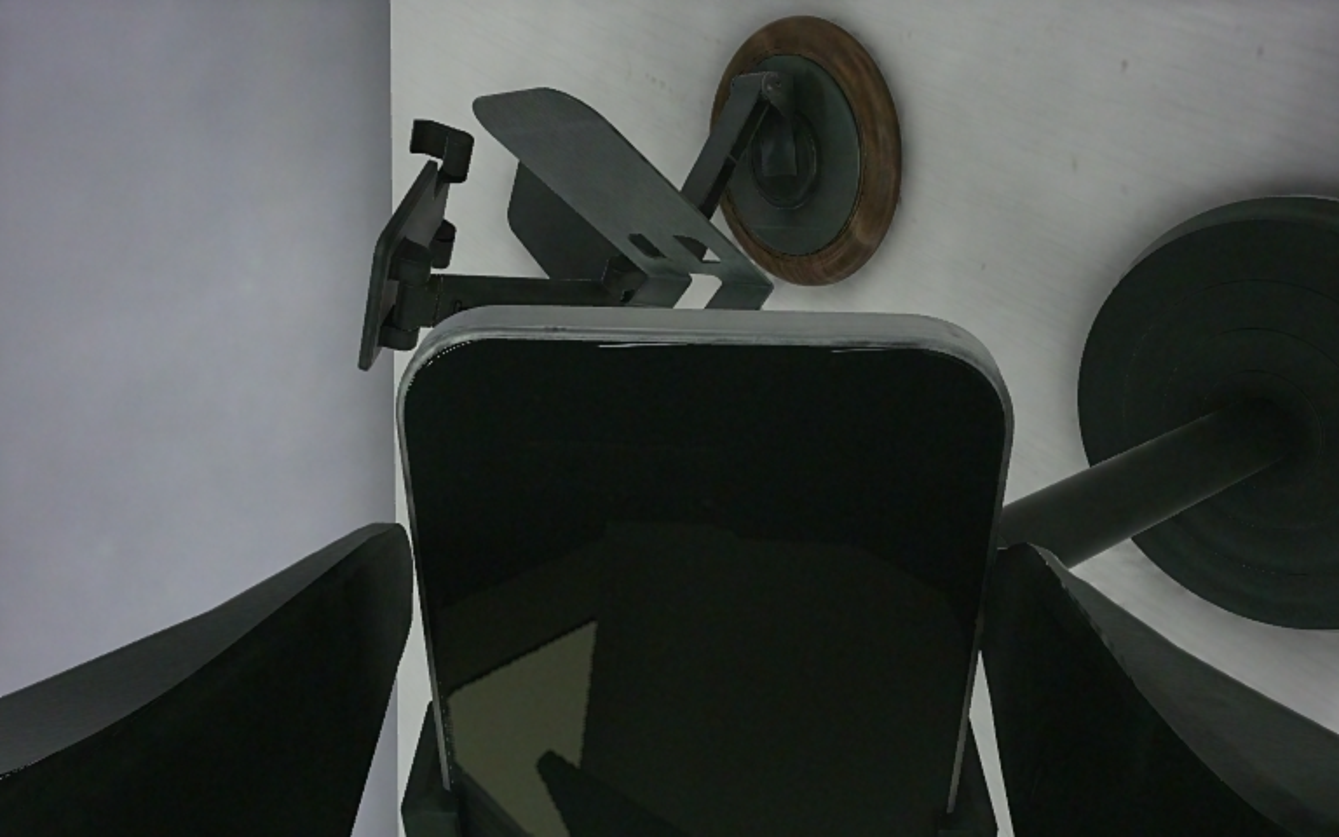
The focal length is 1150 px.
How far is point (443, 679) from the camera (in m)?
0.153
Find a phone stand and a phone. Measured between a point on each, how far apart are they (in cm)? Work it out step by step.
Phone stand: pixel (806, 108), depth ~ 40.3 cm
Phone: pixel (663, 654), depth ~ 14.8 cm
Offset in the image plane ~ 14.7 cm
Depth offset = 40.3 - 14.8 = 25.5 cm
Total distance = sqrt(offset in the image plane**2 + depth offset**2) = sqrt(14.7**2 + 25.5**2) = 29.4 cm
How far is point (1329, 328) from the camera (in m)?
0.272
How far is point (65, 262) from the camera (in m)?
0.643
